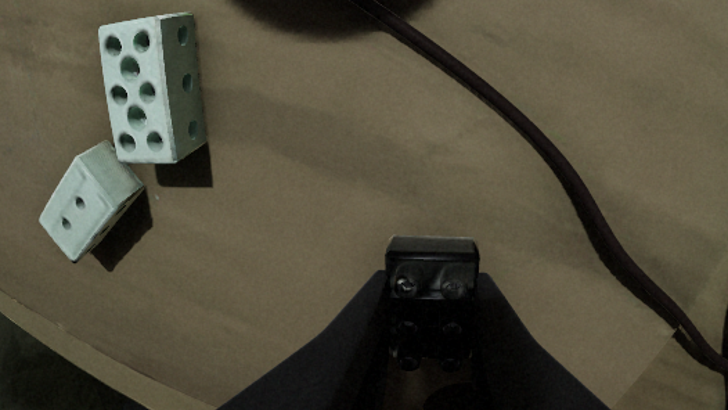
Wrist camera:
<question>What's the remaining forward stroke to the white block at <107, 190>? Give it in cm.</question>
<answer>I'd say 1.0 centimetres.</answer>
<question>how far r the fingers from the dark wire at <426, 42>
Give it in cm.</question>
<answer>6.0 centimetres, roughly.</answer>
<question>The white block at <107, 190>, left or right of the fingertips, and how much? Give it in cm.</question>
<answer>9.5 centimetres to the left to line up with the white block at <107, 190>.</answer>
